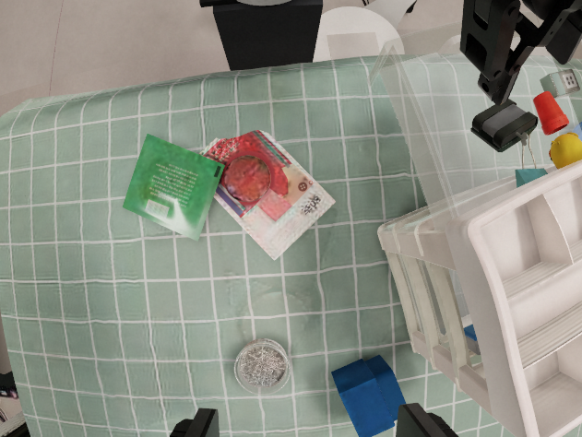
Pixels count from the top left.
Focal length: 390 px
<question>Nearer to camera: the blue block at (374, 408), or the green packet at (184, 189)?
(A) the green packet (B) the blue block</question>
<answer>(B) the blue block</answer>
<question>Judge whether the surface at (243, 203) lies more than 200 millimeters away from the camera.
(A) No (B) Yes</question>
<answer>(B) Yes</answer>
<question>Could you tell me how far apart the blue block at (374, 408) and the green packet at (184, 189) really are?
(A) 1219 millimeters (B) 609 millimeters (C) 304 millimeters</question>
<answer>(C) 304 millimeters</answer>
<question>So how far away from us is the surface at (496, 362) in this picture?
(A) 803 millimeters (B) 404 millimeters (C) 203 millimeters</question>
<answer>(C) 203 millimeters</answer>
<question>Give the depth of the surface at (578, 191) relative to the camera.
(A) 42 millimeters (B) 234 millimeters (C) 132 millimeters (D) 74 millimeters</question>
<answer>(B) 234 millimeters</answer>
<question>quick q: the surface at (461, 41) farther from cam than the surface at (488, 225)?
(A) Yes (B) No</question>
<answer>(B) No</answer>
